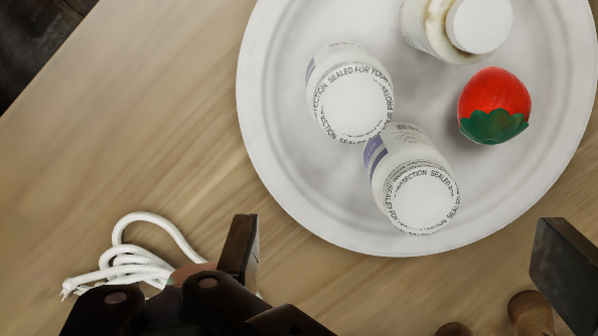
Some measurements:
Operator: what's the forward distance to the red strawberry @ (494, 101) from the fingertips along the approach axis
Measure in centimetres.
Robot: 13.4
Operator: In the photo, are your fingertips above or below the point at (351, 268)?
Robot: Above
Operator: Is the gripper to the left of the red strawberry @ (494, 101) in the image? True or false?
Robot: True
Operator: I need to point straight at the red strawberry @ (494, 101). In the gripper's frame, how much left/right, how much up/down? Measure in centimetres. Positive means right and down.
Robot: (8.0, -1.4)
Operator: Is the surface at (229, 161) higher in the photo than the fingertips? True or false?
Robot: True
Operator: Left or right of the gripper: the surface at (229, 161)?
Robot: left
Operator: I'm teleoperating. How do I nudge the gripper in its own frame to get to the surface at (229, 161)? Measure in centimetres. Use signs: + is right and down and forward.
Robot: (-7.8, 3.6, 17.8)
